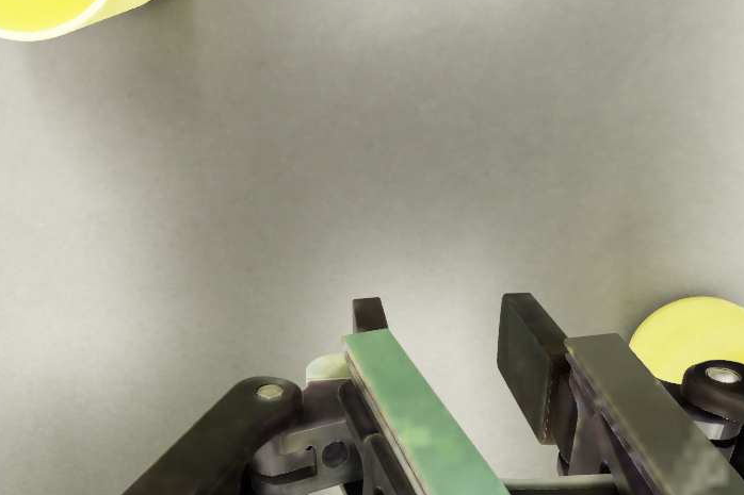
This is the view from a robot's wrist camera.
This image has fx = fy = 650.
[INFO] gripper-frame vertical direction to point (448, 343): Down.
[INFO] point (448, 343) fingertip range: 0.15 m.
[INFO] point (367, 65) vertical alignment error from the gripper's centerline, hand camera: 0.06 m up.
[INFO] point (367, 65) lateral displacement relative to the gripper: 0.01 m to the left.
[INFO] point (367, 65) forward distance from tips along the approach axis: 0.14 m.
